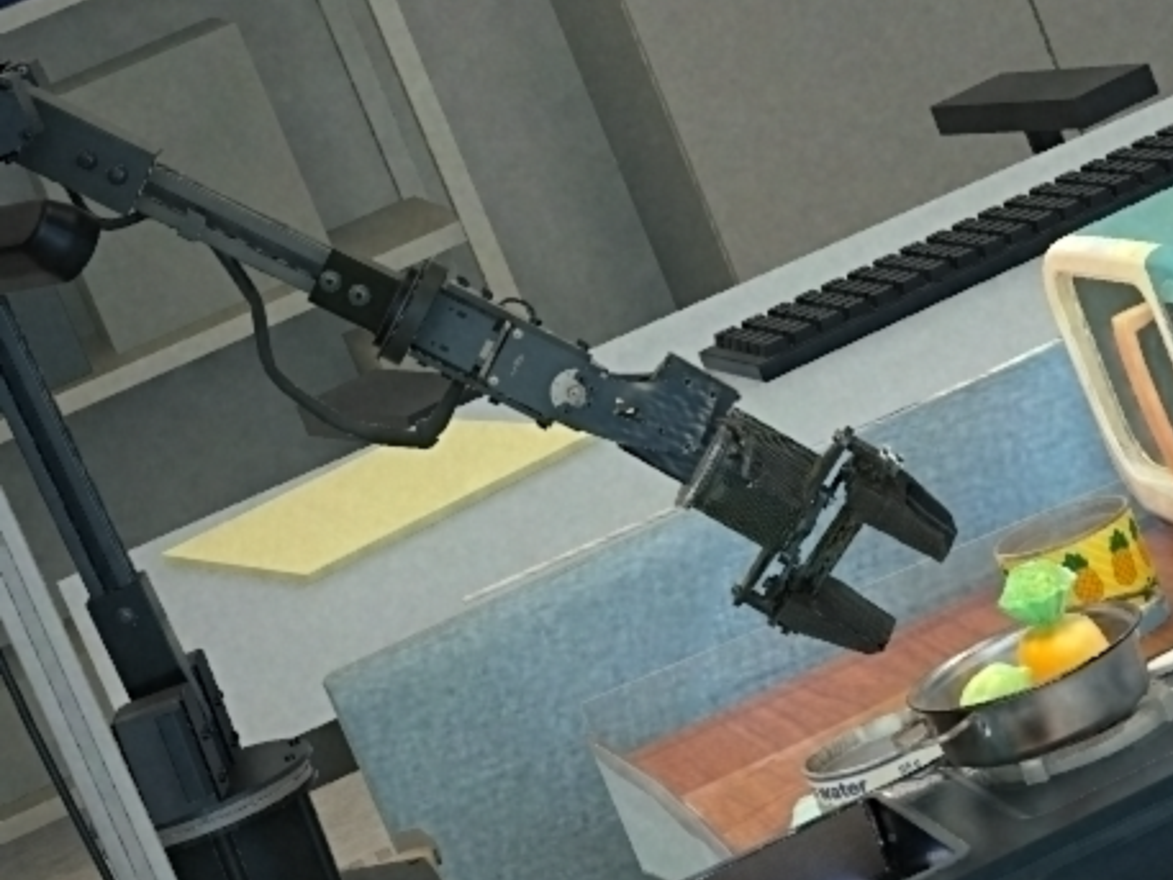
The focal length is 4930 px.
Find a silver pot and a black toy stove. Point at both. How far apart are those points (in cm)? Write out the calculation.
Silver pot: pixel (999, 745), depth ≈ 192.8 cm
Black toy stove: pixel (1066, 863), depth ≈ 185.5 cm
Difference in the image plane ≈ 4.7 cm
Depth difference = 192.8 − 185.5 = 7.3 cm
Total distance = √(difference in the image plane² + depth difference²) = √(4.7² + 7.3²) = 8.7 cm
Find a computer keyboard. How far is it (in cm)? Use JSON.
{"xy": [1056, 209], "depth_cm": 306.2}
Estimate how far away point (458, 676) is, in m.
2.427
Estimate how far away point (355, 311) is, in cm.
205.3
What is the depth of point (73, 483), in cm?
206.2
